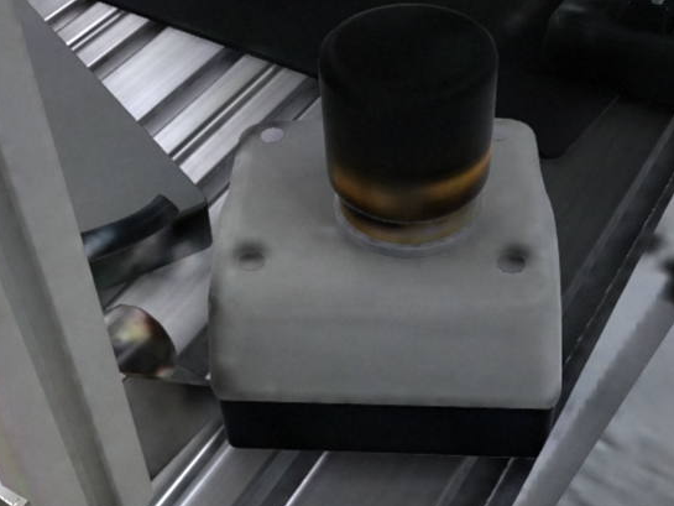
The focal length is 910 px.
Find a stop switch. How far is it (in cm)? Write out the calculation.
Position in the image: (433, 234)
Edge pixels: (384, 6), (384, 453)
Span in the image = 453 − 6 = 447 px
Physical span ≈ 10.1 cm
Depth = focal length × physical span ÷ span in the image = 910 × 10.1 ÷ 447 = 20.6 cm
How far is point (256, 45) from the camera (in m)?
0.35
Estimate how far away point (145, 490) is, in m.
0.22
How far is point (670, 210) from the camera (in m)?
0.26
